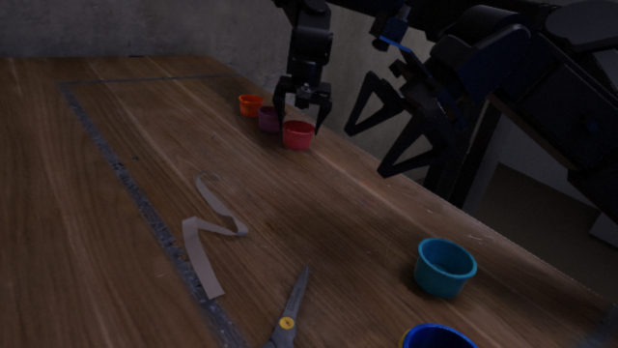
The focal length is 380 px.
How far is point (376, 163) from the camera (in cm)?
78.5
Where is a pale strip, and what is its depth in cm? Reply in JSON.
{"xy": [202, 264], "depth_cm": 46.0}
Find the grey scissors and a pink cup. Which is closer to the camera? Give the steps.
Grey scissors: pixel (282, 338), depth ~ 37.6 cm
Pink cup: pixel (293, 136), depth ~ 76.2 cm
Comparison: 37.6 < 76.2
Answer: grey scissors
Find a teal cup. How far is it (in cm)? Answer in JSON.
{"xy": [436, 259], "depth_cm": 52.1}
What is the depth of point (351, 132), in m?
0.48
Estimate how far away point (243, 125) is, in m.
0.85
